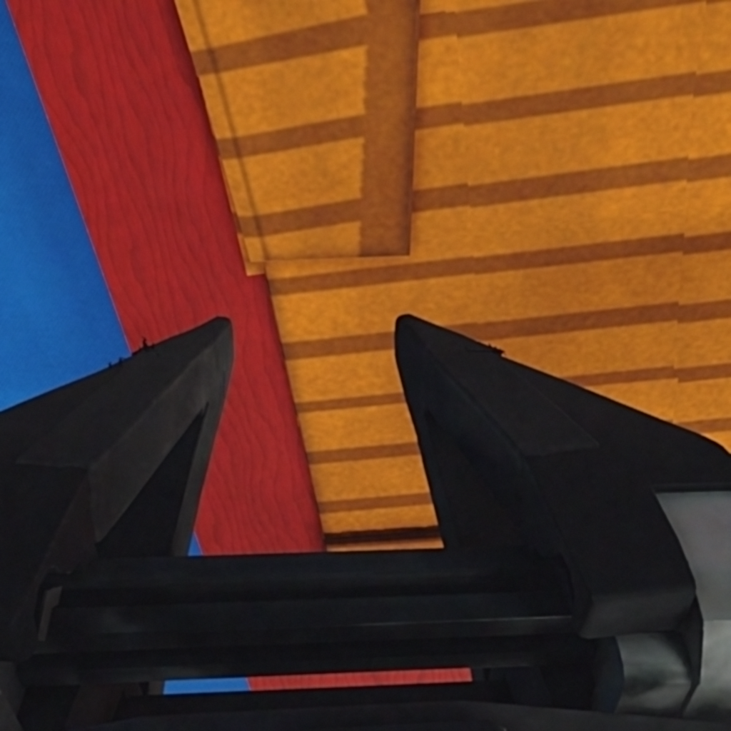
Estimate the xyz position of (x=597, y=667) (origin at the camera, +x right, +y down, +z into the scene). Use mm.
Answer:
(27, 35, 90)

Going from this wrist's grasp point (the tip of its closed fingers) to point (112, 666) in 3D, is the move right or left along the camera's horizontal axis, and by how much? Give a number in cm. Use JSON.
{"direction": "left", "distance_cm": 1.8}

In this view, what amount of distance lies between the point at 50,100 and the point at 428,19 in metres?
0.12

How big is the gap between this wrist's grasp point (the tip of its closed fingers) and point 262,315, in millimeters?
116

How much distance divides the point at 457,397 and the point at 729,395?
21.0cm

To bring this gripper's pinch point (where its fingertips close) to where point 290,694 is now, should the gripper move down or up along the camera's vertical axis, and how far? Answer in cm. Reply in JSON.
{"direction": "down", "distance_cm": 5.3}

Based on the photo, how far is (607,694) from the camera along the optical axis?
0.273 ft

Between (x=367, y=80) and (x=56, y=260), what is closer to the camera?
(x=367, y=80)

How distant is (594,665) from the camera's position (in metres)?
0.09

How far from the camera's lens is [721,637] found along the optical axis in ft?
0.25

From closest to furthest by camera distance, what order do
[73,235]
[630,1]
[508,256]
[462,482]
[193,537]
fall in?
[462,482], [630,1], [508,256], [73,235], [193,537]

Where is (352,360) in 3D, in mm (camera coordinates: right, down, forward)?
(-5, -2, 280)

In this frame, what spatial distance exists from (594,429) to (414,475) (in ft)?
0.70

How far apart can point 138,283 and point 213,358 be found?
140 mm

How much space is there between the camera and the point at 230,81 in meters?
0.23

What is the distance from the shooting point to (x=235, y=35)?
0.718ft

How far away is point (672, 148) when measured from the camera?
238mm

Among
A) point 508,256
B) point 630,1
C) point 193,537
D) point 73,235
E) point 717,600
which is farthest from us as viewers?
point 193,537

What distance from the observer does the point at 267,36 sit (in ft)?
0.72

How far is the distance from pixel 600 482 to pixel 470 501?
46 mm

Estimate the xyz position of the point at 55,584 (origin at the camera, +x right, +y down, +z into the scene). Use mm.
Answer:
(-35, 25, 87)

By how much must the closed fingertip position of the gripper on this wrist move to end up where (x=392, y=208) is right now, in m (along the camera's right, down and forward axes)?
(0.020, -0.044, 0.081)

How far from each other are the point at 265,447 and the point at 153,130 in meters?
0.13

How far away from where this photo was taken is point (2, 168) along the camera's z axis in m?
0.32

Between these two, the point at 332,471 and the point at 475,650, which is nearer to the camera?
the point at 475,650

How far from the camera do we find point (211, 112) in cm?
23.2

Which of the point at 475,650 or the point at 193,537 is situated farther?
the point at 193,537
